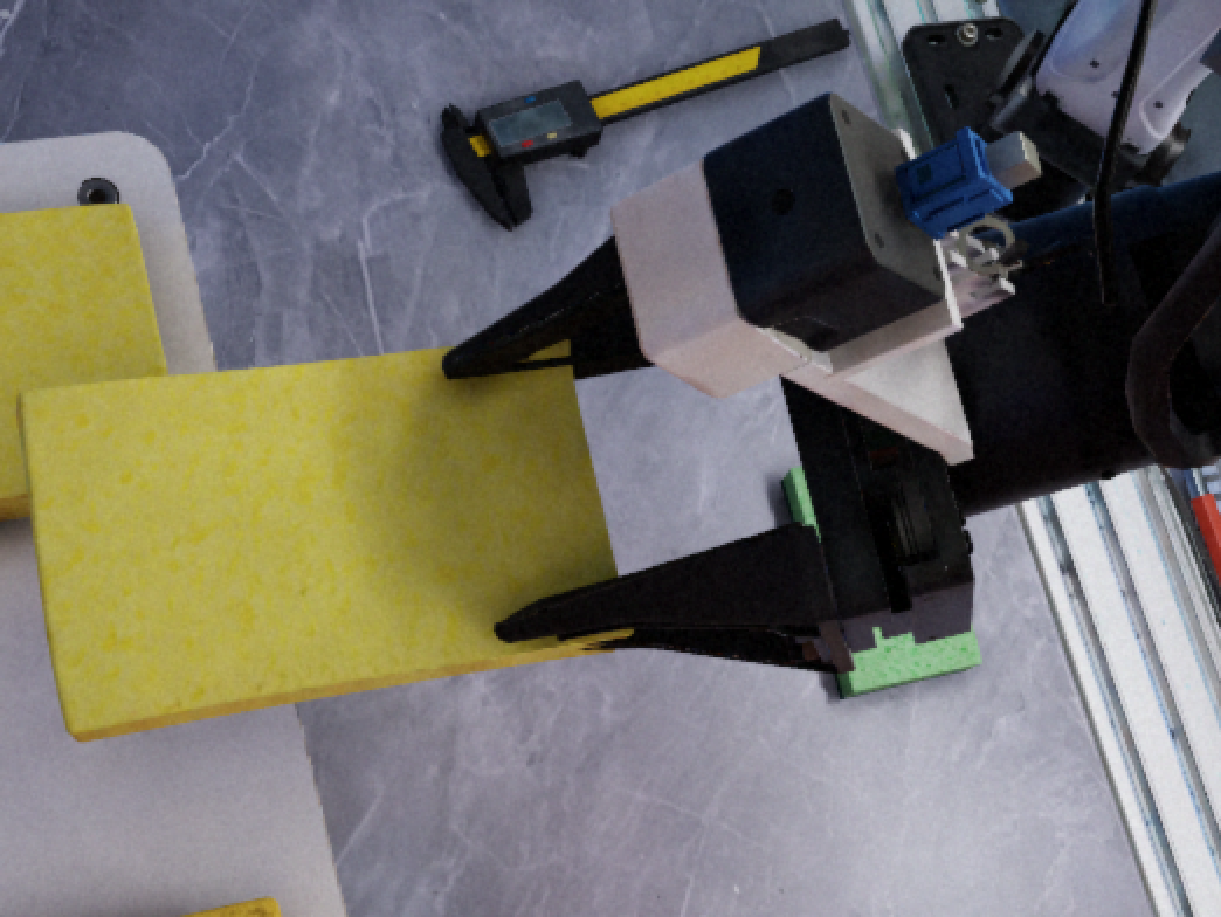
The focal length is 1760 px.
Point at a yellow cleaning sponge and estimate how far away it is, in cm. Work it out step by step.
Pixel: (211, 518)
Opposite edges: (37, 569), (593, 474)
Apparent size = √((593 − 37)² + (569 − 474)²) = 564 px
Physical size ≈ 11.9 cm
Depth = focal length × physical size / apparent size = 1760 × 11.9 / 564 = 37.1 cm
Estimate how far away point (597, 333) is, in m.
0.411
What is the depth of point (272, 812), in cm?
43.4
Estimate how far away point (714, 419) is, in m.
0.883
